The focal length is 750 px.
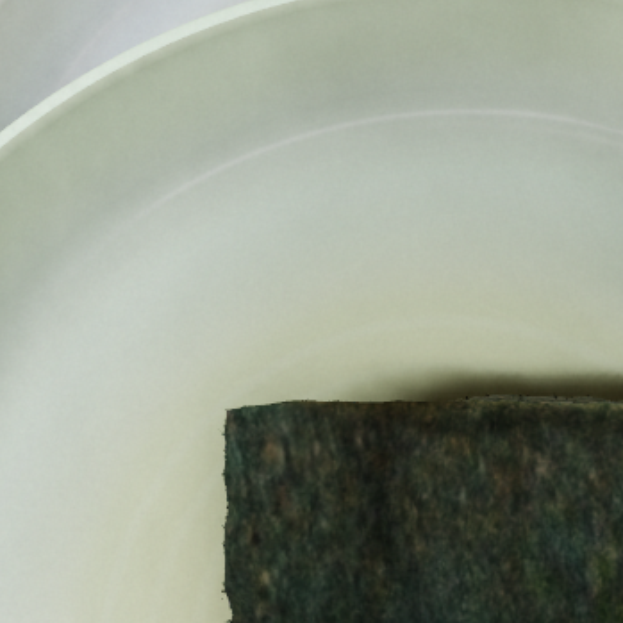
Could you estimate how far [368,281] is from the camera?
117 millimetres

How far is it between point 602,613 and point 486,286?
0.05m

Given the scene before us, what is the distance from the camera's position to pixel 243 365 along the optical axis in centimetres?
11.8

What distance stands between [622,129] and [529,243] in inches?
0.85

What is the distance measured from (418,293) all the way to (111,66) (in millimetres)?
51

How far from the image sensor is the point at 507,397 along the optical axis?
0.280 feet

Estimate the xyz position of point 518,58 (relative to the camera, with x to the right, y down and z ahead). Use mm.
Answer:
(30, -36, 112)

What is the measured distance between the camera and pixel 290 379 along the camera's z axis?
0.12 m

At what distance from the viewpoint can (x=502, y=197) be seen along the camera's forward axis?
0.379 ft

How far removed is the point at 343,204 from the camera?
0.12m

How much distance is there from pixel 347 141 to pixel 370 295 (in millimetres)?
25

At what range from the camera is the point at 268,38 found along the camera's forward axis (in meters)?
0.11

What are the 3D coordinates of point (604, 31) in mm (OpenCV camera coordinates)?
(40, -38, 104)

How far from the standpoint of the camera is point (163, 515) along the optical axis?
4.48 inches

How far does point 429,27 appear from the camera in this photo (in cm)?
11.2

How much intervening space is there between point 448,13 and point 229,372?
60 mm

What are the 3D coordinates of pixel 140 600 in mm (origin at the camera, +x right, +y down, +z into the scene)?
(-25, 43, 111)

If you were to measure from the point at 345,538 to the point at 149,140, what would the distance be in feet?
0.23
